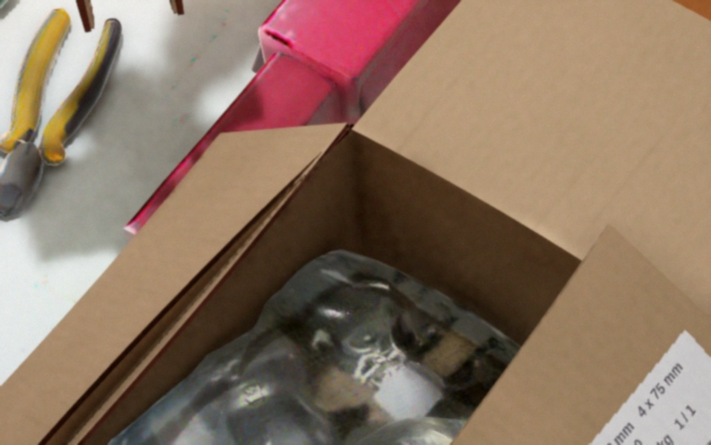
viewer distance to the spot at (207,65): 88.3 cm
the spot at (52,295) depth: 80.7 cm
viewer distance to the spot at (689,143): 62.8 cm
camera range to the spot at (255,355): 67.7 cm
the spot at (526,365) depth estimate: 53.1 cm
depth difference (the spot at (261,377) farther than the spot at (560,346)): 13.1 cm
